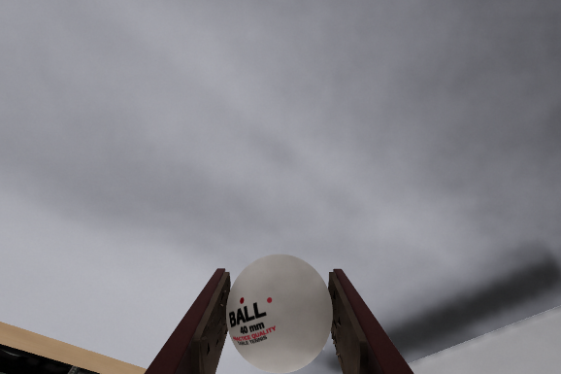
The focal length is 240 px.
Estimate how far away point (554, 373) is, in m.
0.132
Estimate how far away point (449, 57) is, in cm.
11.8
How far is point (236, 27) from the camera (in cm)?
11.2
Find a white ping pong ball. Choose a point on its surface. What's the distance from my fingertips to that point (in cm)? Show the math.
Where the fingertips would meet: at (279, 296), depth ≈ 10.2 cm
White ping pong ball: at (277, 308), depth ≈ 7.6 cm
Forward = object depth - fingertip depth = 7.6 - 10.2 = -2.6 cm
Right of the fingertips ≈ -0.1 cm
Down from the fingertips ≈ -0.8 cm
Total distance = √(forward² + right² + down²) = √((-2.6)² + (-0.1)² + (-0.8)²) = 2.7 cm
